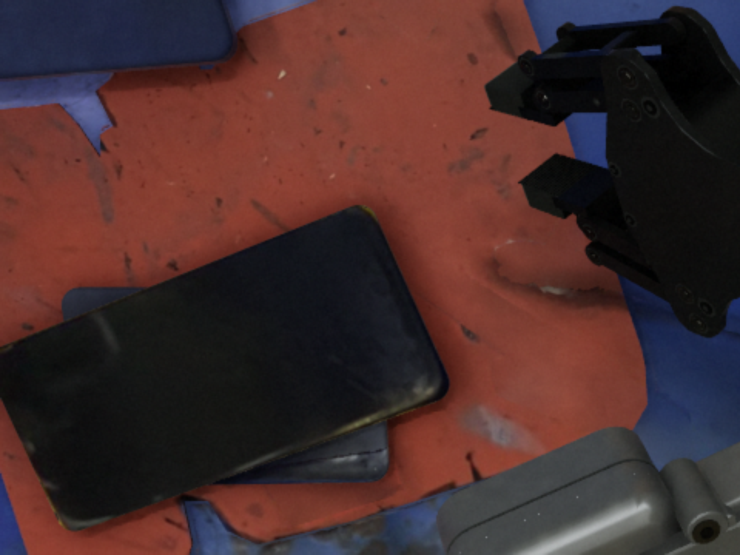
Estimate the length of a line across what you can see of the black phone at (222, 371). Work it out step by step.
Physical size ≈ 16.1 cm
Endpoints: (24, 451), (413, 296)
Size in the image = √((413 - 24)² + (451 - 296)²) = 419 px
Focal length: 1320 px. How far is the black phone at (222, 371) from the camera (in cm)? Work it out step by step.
Distance from the camera = focal length · physical size / size in the image = 1320 · 16.1 / 419 = 50.7 cm
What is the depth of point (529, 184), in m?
0.40
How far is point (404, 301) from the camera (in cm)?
49.5
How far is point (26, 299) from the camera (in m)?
0.52
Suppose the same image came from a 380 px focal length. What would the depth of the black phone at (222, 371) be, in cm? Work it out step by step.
Distance from the camera = focal length · physical size / size in the image = 380 · 16.1 / 419 = 14.6 cm
